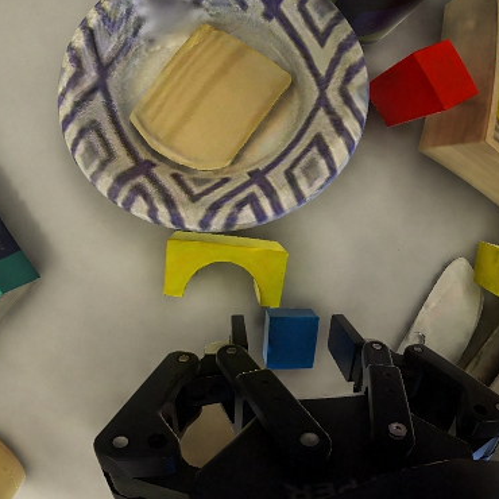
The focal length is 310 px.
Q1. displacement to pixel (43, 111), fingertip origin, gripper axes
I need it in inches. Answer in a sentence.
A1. The hand-frame displacement from the fingertips to pixel (43, 111) is 5.8 inches to the left, 5.3 inches up and 0.8 inches forward.

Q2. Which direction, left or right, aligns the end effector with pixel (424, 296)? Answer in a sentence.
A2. For alignment with pixel (424, 296), the direction of travel is right.

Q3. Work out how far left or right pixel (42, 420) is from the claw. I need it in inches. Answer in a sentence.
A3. Seen from the wrist camera, pixel (42, 420) is offset from the fingertips by 7.8 inches to the left.

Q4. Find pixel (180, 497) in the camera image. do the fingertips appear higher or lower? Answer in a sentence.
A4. The fingertips are higher in the camera image.

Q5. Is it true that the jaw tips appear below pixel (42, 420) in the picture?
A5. No.

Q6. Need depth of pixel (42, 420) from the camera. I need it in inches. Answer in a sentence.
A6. Pixel (42, 420) lies at roughly 8.9 inches from the camera.

